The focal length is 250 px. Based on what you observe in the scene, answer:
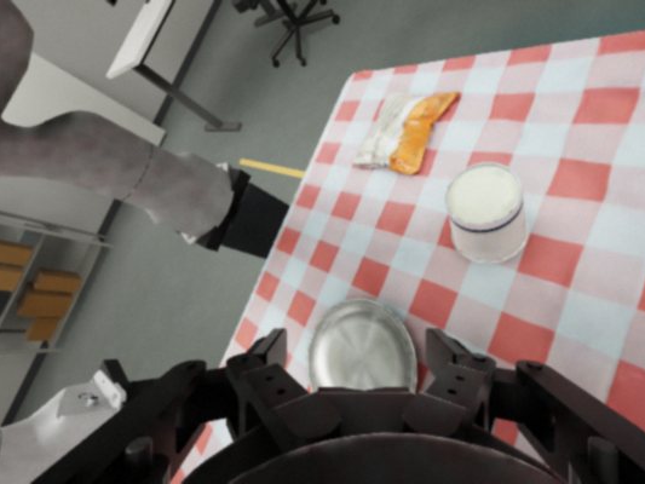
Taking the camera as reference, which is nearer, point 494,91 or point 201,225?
point 494,91

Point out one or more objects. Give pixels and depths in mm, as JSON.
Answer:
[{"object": "white paper cup", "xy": [483, 213], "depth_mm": 184}]

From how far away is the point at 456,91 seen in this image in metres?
0.318

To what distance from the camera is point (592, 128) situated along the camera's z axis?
221 mm

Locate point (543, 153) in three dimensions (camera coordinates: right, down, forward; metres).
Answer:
(0.227, -0.091, 0.239)

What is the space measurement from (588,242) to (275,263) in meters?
0.382

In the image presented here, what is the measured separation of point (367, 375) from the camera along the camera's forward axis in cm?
28.1

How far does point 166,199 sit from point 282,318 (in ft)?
0.941

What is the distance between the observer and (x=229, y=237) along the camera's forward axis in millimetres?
538

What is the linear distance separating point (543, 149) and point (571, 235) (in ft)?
0.310

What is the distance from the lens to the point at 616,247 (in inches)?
7.44

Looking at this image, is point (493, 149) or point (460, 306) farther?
point (493, 149)

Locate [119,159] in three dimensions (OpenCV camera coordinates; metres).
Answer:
(-0.292, -0.121, 0.400)

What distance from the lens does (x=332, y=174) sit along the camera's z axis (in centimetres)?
40.8

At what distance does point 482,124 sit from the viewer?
0.286 m

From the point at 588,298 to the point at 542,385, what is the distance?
18.6cm

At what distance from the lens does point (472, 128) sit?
0.291 meters

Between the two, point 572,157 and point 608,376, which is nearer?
point 608,376
